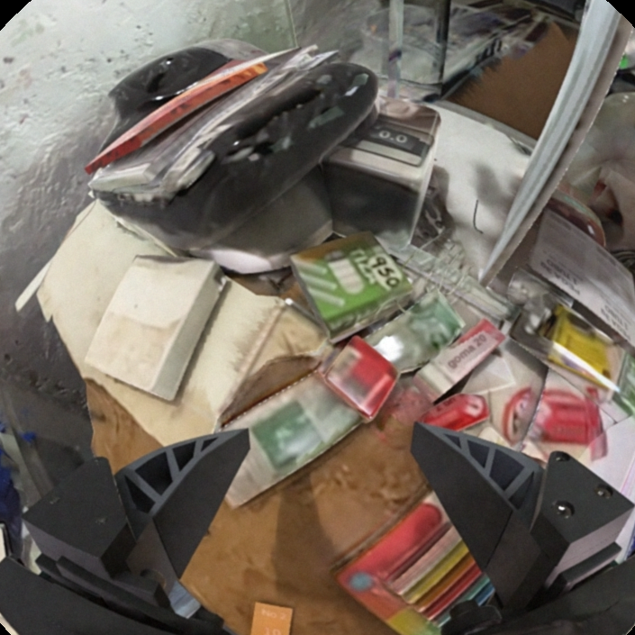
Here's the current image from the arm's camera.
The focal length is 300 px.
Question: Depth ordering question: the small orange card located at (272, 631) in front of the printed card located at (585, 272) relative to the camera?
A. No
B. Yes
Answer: B

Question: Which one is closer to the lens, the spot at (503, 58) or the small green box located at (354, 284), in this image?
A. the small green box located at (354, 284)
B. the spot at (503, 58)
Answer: A

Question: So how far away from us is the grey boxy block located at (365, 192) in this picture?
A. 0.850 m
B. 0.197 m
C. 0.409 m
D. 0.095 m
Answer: B

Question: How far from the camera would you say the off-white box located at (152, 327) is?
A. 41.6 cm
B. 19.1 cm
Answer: B

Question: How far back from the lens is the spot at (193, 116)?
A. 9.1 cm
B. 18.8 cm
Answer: B

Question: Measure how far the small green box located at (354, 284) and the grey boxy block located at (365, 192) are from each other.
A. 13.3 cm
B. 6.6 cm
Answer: B

